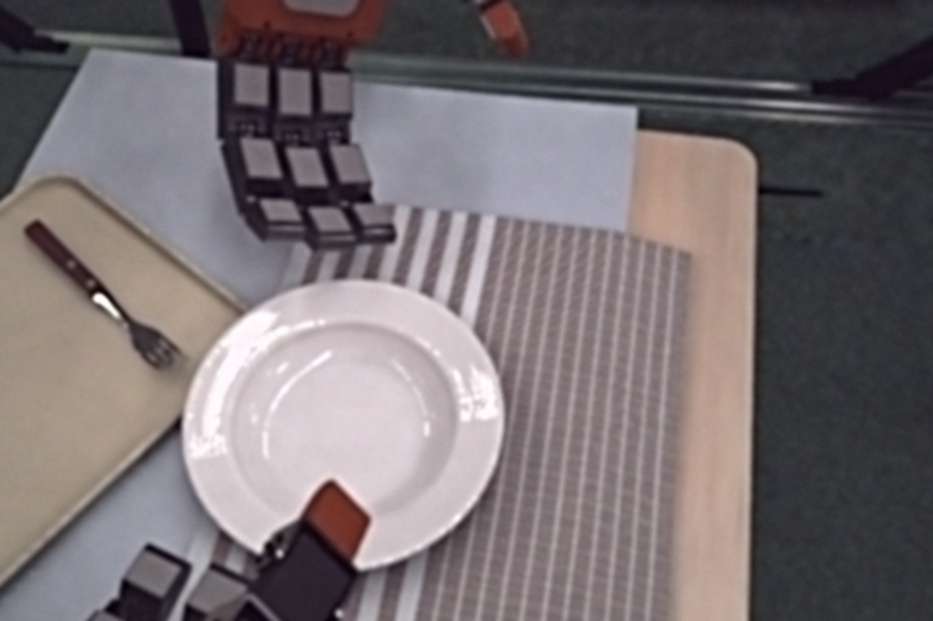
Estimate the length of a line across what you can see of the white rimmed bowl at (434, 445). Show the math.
Physical span ≈ 21.2 cm
Edges: (187, 397), (500, 445)
Span in the image = sqrt((500 - 187)^2 + (445 - 397)^2) = 317 px
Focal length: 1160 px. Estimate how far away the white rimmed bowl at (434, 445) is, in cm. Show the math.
Depth = focal length * physical span / span in the image = 1160 * 21.2 / 317 = 77.6 cm
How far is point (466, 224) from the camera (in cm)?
90.6
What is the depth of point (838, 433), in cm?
144.7
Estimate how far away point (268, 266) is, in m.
0.903
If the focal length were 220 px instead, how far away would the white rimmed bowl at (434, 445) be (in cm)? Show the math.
Depth = focal length * physical span / span in the image = 220 * 21.2 / 317 = 14.7 cm
